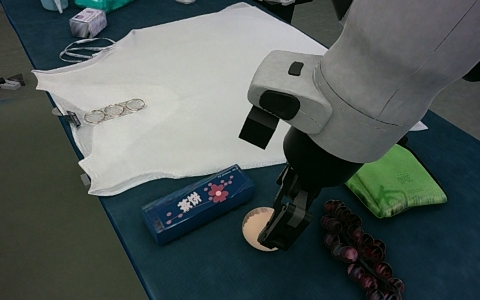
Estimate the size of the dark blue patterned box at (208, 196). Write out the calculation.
Real span: about 16.0 cm
Endpoints: (147, 227), (248, 177)
Span in the image = sqrt((248 - 147)^2 + (227 - 177)^2) = 113 px
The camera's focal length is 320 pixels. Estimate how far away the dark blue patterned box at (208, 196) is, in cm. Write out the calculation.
Distance from the camera = focal length * real span / span in the image = 320 * 16.0 / 113 = 45.3 cm
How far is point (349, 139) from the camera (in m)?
0.235
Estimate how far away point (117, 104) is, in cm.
60.8
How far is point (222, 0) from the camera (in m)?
1.032
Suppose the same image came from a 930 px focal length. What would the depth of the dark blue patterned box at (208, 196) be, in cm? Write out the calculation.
Distance from the camera = focal length * real span / span in the image = 930 * 16.0 / 113 = 131.7 cm
